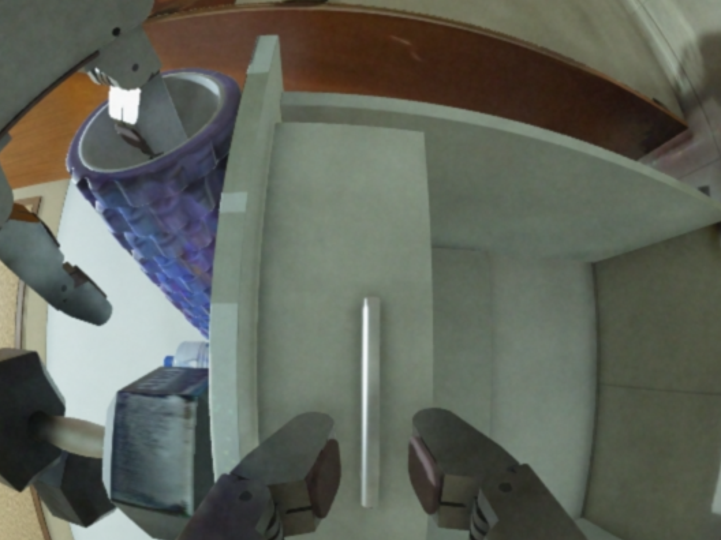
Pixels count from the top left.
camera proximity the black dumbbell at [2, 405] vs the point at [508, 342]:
The black dumbbell at [2, 405].
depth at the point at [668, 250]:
0.523 m.
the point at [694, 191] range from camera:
0.329 m.
